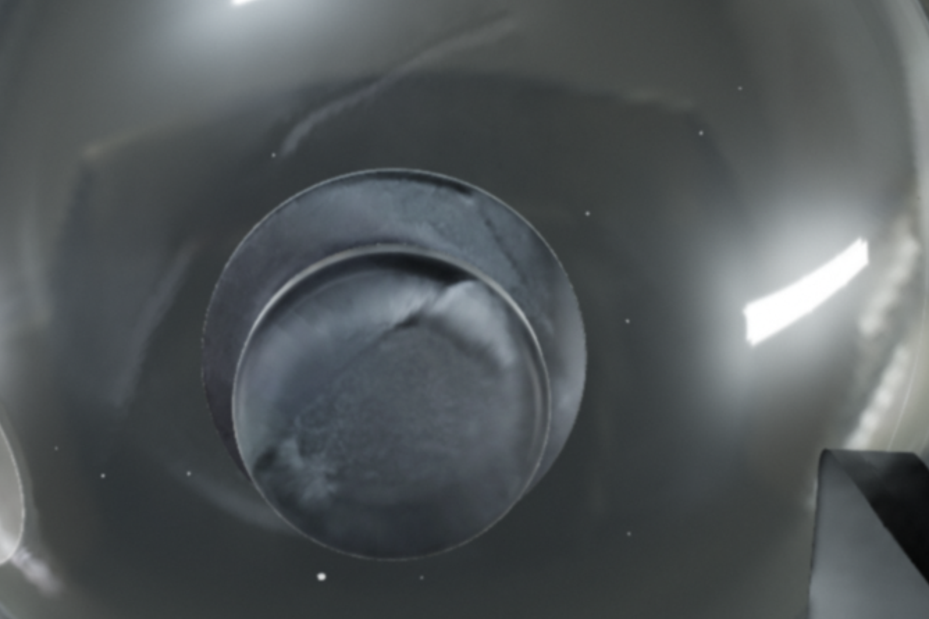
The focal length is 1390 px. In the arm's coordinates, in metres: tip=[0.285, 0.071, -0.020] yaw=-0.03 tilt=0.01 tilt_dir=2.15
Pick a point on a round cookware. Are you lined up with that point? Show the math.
Round cookware: pixel (150, 212)
Where the gripper would land: (372, 337)
Gap right in the image ≈ -0.032 m
Gap up in the image ≈ 0.011 m
Image right, in the arm's axes = (cos(yaw), sin(yaw)) = (cos(-0.03), sin(-0.03)) = (1.000, -0.030)
Image up, in the arm's axes = (-sin(yaw), cos(yaw)) = (0.030, 1.000)
Move = gap right × image right + gap up × image up = -0.032 × (1.000, -0.030) + 0.011 × (0.030, 1.000) = (-0.032, 0.012) m
New position = tip + move = (0.285, 0.071) + (-0.032, 0.012) = (0.253, 0.083) m
Distance to move = √((-0.032)² + 0.012²) = 0.034 m
Lined up (within 0.02 m)? 0.034 ≥ 0.02, so no
